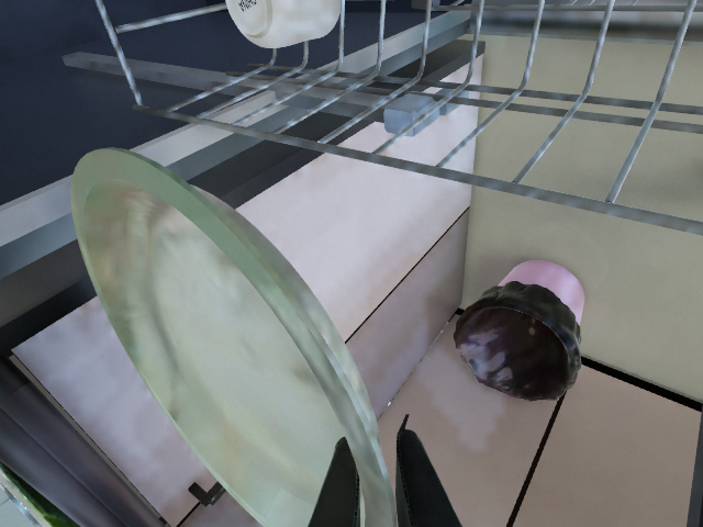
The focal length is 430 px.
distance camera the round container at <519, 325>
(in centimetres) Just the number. 97.2
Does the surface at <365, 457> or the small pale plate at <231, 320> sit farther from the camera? small pale plate at <231, 320>
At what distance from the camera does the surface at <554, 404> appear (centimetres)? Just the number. 87.7
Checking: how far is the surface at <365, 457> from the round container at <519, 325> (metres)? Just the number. 0.977
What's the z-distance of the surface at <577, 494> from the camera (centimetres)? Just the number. 74.2
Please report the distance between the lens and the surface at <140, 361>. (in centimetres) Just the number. 16.7
